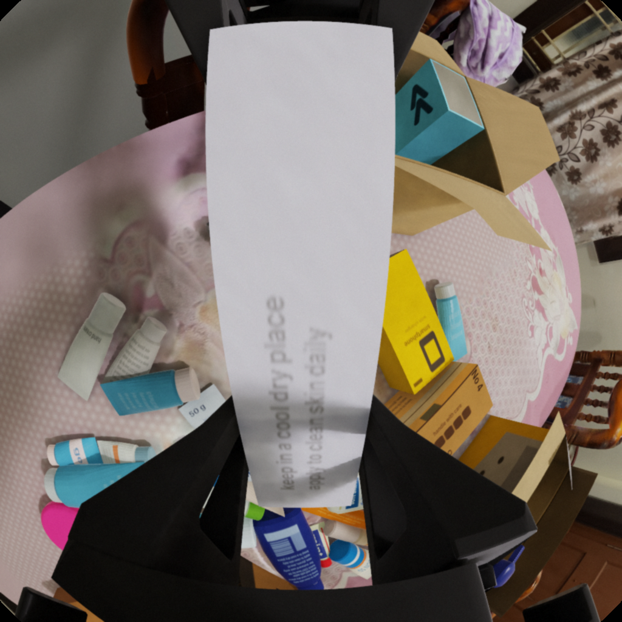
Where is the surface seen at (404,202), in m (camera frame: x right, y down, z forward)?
(0.107, -0.125, 0.309)

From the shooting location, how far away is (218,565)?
5.3 cm

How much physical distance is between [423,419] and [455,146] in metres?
0.341

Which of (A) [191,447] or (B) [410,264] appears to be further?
(B) [410,264]

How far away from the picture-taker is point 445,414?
12.84 inches

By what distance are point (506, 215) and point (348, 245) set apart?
9.47 inches

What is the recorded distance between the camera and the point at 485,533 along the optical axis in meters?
0.032

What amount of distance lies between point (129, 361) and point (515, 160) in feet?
1.685

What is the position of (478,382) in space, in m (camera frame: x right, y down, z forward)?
(0.230, 0.099, 0.348)

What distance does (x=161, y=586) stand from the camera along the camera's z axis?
0.98 inches

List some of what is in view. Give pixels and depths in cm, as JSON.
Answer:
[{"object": "teal blue tube", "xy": [126, 392], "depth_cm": 27.6}, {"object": "small tube", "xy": [76, 447], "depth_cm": 25.5}]

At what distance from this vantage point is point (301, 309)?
68 mm

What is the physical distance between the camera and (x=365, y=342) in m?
0.072

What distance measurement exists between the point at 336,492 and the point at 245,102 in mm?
129

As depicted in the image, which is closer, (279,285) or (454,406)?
(279,285)

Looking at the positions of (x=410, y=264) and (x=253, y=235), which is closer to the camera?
(x=253, y=235)

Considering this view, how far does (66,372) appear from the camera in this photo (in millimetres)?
265

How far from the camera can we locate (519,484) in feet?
0.916
